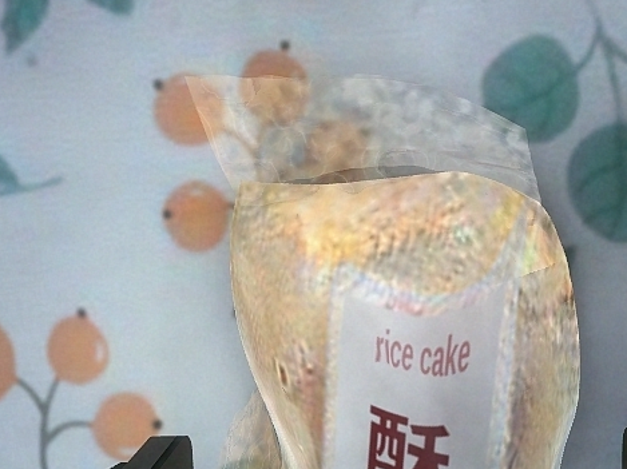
(1) In the wrist view, how should the gripper be shifted to sit in line with the spot at x=555, y=36 (millimetres)? Tell me briefly.
Solution: About 43 millimetres right and 97 millimetres up.
(2) Relative to the gripper, how far over to the left or right is the spot at x=90, y=397 (millimetres)? Answer in a sentence.
Solution: It comes to 96 millimetres left.
(3) Along the gripper's pointing direction, would the spot at x=90, y=397 lie beyond a 100 millimetres advance?
Solution: no
